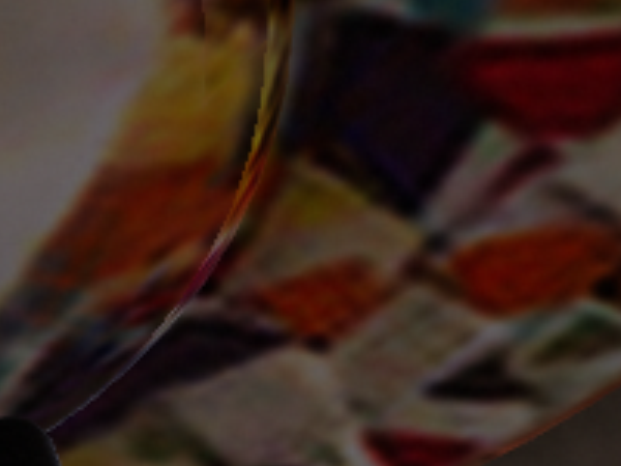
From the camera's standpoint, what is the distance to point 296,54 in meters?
0.140

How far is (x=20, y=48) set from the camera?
0.130m

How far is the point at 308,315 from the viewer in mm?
156

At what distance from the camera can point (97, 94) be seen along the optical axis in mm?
133

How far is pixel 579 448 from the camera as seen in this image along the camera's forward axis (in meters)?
0.195

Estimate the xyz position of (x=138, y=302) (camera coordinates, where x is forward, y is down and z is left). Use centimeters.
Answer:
(14.7, 0.5, 1.2)

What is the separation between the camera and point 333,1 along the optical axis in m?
0.138

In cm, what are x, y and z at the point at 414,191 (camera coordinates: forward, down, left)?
(14.9, -0.3, -0.7)

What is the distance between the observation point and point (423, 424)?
16.5 cm

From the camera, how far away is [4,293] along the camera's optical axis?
0.471 ft

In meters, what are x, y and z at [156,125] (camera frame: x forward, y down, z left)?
(0.136, -0.007, 0.010)

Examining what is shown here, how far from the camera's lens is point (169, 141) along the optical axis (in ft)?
0.450
